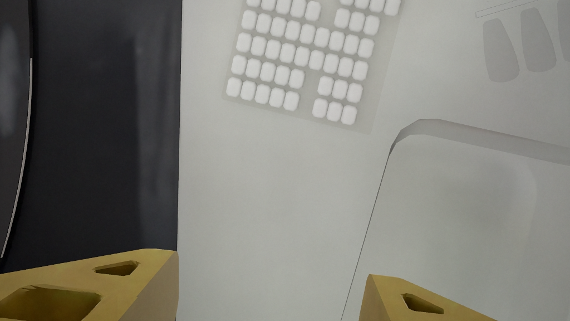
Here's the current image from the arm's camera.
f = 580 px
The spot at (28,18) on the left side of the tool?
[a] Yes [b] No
[a] Yes
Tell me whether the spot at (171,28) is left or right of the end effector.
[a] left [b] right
[a] left
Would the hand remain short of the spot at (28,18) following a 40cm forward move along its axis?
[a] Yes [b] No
[b] No
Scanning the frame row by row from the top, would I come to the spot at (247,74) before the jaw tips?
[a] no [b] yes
[b] yes
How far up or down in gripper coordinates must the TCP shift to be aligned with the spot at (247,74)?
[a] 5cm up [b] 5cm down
[b] 5cm down
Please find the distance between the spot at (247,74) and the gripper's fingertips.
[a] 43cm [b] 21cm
[b] 21cm
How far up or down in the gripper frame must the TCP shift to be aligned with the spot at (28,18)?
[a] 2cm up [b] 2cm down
[b] 2cm down
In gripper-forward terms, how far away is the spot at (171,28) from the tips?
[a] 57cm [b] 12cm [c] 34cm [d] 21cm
[d] 21cm
